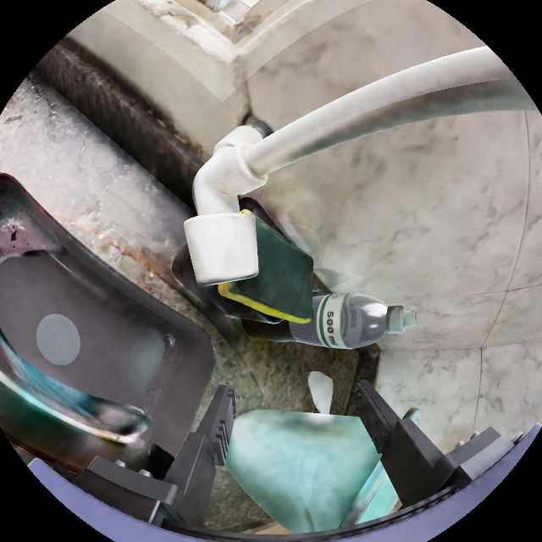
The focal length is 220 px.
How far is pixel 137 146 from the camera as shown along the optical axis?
20.7 cm

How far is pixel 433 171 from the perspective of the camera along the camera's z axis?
0.468 ft

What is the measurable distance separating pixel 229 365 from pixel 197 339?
0.064 meters

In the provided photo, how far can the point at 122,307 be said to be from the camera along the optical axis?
0.298 metres

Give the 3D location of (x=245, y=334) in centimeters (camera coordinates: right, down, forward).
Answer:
(-4.1, 10.0, 33.0)

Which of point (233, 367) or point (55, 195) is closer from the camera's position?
point (55, 195)

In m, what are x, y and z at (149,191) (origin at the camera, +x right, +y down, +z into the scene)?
(-0.163, -0.106, 0.244)

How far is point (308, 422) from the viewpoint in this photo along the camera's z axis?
22.9 cm

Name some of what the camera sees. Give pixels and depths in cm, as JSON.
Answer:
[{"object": "white tap", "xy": [401, 107], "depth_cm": 4.4}, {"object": "white pipe fitting", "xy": [219, 238], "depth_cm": 11.4}]

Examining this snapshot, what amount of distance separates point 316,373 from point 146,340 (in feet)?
1.063

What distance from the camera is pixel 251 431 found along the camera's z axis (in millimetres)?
235

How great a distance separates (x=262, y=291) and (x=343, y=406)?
575 millimetres

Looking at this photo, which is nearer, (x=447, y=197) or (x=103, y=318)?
(x=447, y=197)

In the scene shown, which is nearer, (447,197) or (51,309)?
(447,197)

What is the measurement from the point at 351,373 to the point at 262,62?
2.363 ft

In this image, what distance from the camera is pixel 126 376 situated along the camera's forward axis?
0.281 metres

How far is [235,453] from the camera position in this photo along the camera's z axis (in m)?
0.218

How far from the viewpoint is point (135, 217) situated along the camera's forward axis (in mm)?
230
